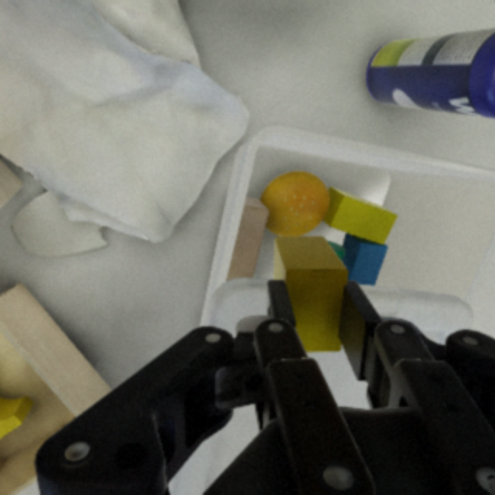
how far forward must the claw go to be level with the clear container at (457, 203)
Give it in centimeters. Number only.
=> 16.9
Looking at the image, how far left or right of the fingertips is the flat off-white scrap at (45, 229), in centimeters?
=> 18.4 left
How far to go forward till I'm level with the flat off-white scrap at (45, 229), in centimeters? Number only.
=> 17.0
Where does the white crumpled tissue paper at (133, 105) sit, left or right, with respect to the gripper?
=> left
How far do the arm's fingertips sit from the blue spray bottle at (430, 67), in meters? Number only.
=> 0.197
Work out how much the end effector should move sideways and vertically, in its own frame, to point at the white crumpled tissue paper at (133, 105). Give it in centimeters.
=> 9.8 left / 7.5 up
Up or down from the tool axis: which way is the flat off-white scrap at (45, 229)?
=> down
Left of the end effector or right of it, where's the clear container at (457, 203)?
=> right
